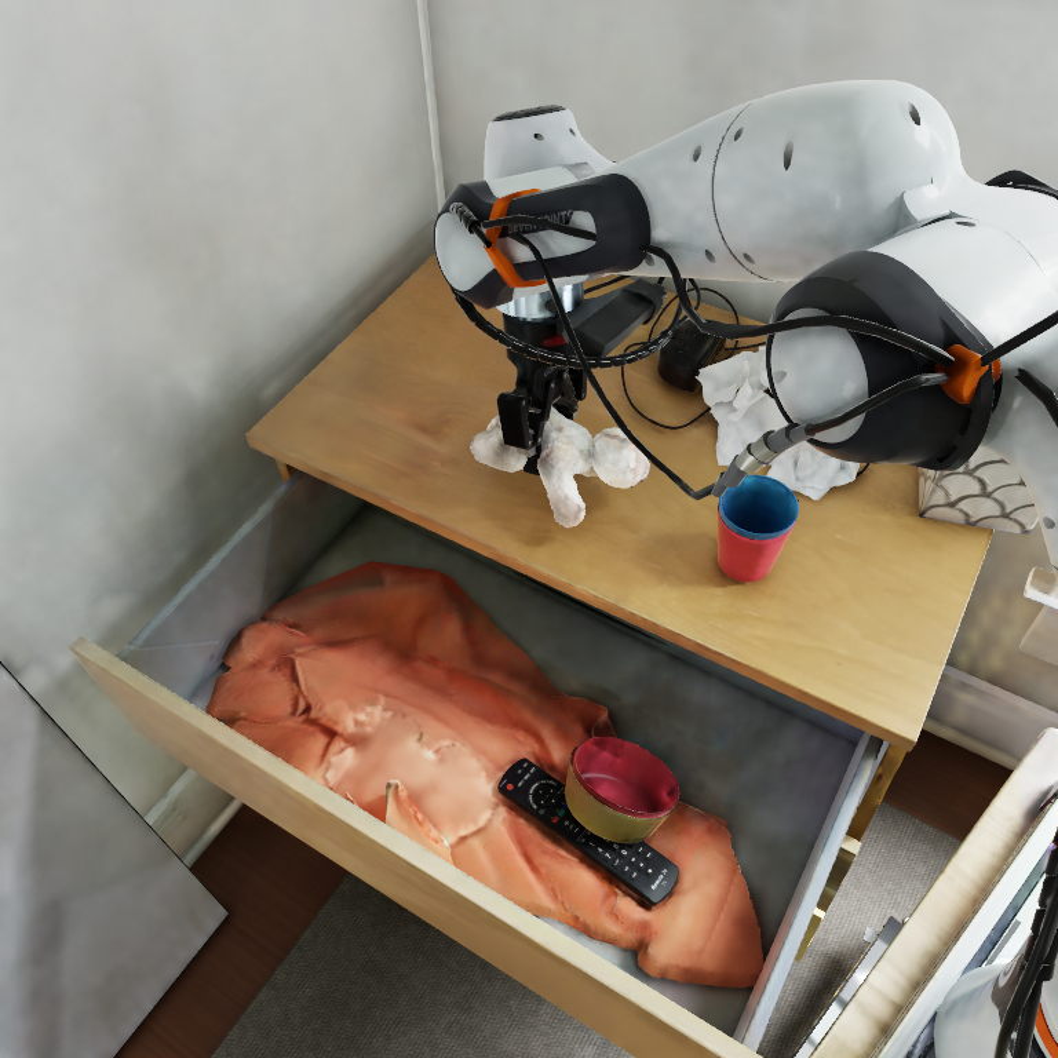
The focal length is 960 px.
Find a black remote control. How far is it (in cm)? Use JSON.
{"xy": [619, 863], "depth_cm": 100.1}
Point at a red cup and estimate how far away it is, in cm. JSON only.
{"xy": [733, 558], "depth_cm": 96.0}
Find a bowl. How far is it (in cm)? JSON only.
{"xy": [602, 820], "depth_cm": 98.4}
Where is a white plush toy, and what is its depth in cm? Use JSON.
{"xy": [630, 464], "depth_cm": 96.3}
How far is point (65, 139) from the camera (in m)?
0.883
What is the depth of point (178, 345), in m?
1.110
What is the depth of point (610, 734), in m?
1.124
